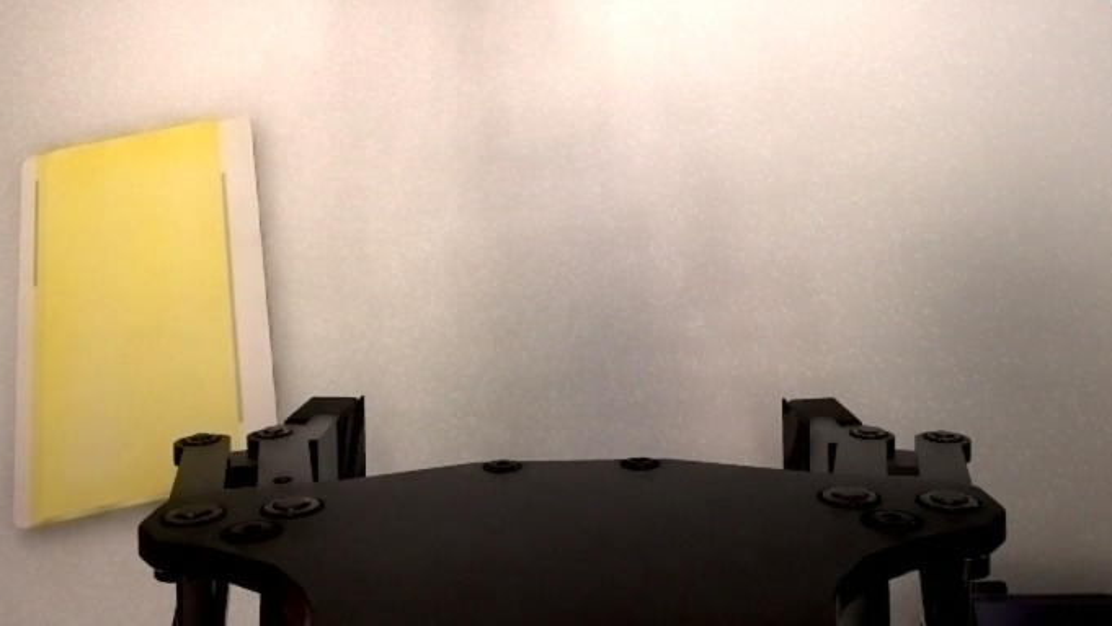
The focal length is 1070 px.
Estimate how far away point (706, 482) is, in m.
0.120
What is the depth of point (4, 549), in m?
0.212
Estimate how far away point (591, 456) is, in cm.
21.8
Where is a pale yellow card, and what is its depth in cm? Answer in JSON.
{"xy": [98, 411], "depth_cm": 21.9}
